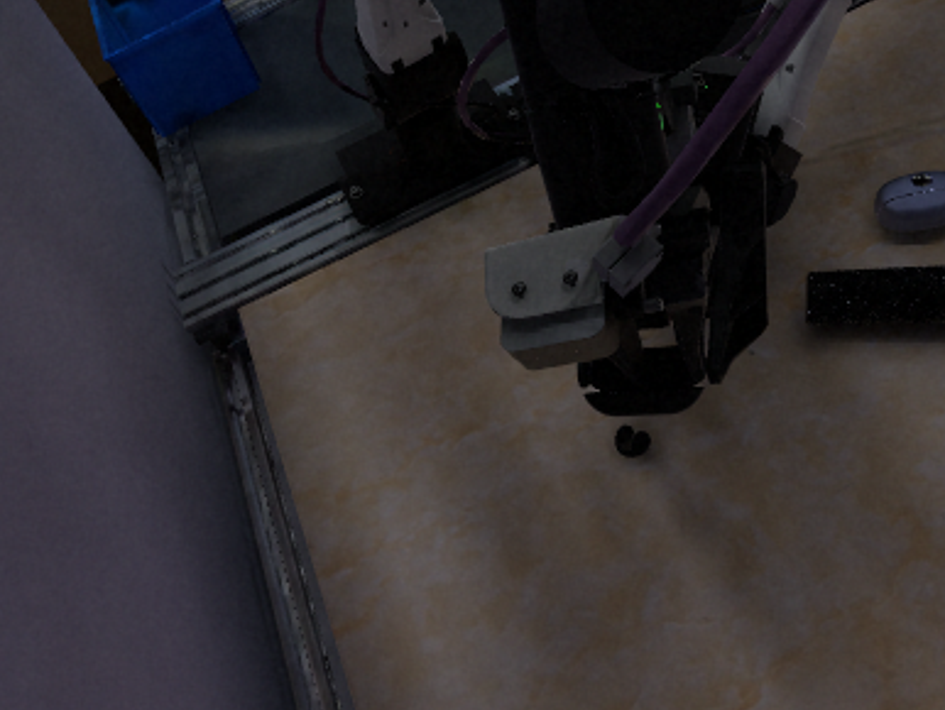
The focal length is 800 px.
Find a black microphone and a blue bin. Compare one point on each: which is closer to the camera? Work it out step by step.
Black microphone: at (907, 285), depth ≈ 56.2 cm
Blue bin: at (170, 79), depth ≈ 95.5 cm
Compare the depths: 56.2 < 95.5
Closer to the camera: black microphone
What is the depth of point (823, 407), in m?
0.576
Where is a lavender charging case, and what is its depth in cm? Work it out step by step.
Position in the image: (902, 206)
Opposite edges: (921, 171), (921, 230)
Span in pixels = 230 - 171 = 59 px
Real span ≈ 4.7 cm
Distance = focal length · real span / span in pixels = 800 · 4.7 / 59 = 63.7 cm
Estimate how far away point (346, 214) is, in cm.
83.4
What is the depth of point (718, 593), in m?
0.530
